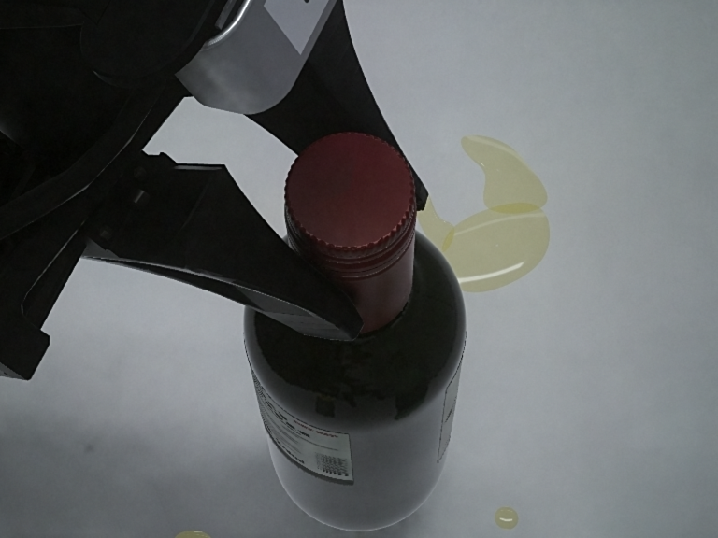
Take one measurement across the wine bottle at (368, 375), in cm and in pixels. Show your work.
Real span: about 5.7 cm
Edge pixels: (253, 382), (460, 371)
Apparent span = sqrt((460 - 253)^2 + (382 - 371)^2) = 207 px
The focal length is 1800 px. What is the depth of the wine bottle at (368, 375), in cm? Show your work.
Depth = focal length * real span / apparent span = 1800 * 5.7 / 207 = 49.6 cm
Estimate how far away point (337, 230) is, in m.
0.399
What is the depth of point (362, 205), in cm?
40.1
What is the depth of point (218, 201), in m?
0.379
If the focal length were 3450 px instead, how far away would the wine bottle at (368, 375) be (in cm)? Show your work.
Depth = focal length * real span / apparent span = 3450 * 5.7 / 207 = 95.0 cm
